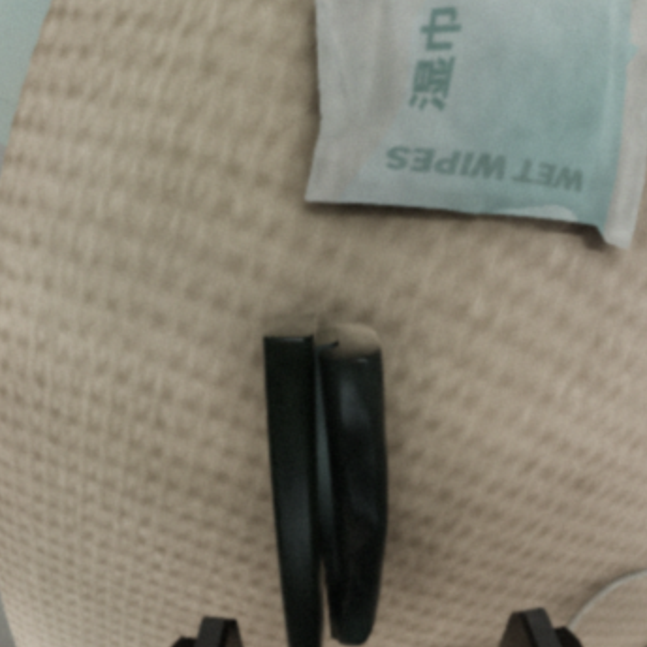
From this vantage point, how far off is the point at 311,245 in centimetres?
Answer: 12.3 centimeters
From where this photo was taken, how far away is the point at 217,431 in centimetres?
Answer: 14.2 centimeters
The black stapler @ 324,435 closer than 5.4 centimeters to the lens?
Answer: no
